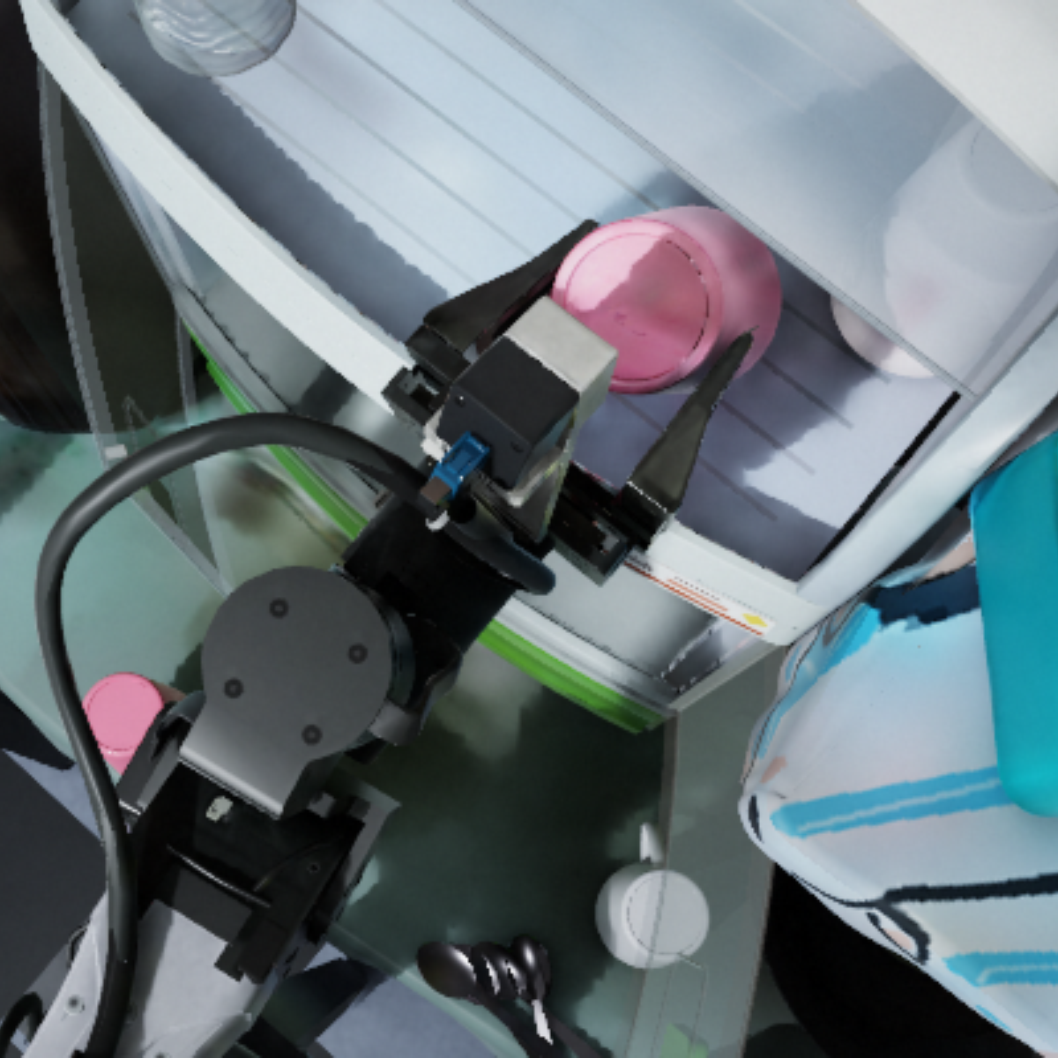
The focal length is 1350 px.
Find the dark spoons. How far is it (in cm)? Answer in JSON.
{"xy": [480, 969], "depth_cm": 107.7}
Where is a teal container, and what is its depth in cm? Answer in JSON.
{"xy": [1051, 514], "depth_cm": 42.6}
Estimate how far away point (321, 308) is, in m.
0.60
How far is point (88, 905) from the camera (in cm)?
191.5
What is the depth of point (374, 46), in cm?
66.3
